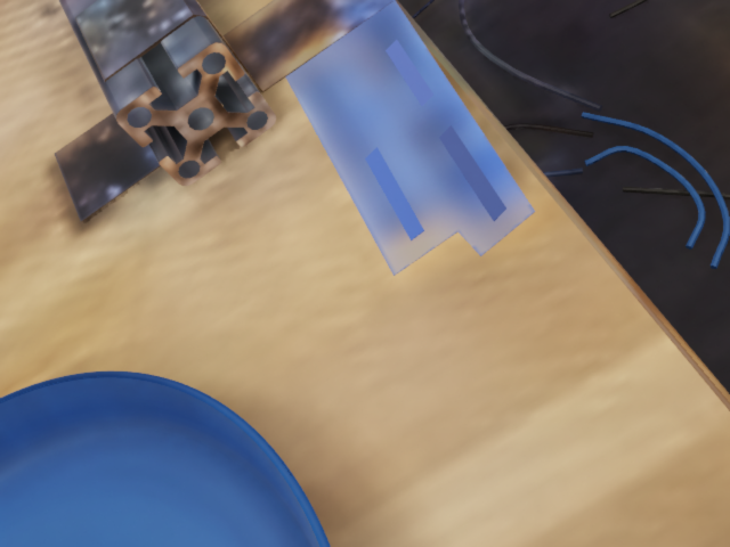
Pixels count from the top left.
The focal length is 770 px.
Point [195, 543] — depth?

Point [195, 543] has a depth from the camera of 7.6 inches.

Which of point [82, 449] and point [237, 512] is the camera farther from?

In this photo, of point [82, 449] and point [237, 512], the more distant one is point [82, 449].

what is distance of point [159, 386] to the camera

The camera sees point [159, 386] at a depth of 7.9 inches.

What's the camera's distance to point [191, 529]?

The estimated depth of point [191, 529] from the camera is 7.7 inches.

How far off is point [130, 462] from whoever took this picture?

The distance from the camera to point [130, 462] is 8.4 inches.

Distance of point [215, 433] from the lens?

Seen from the camera, point [215, 433] lies at a depth of 7.8 inches.

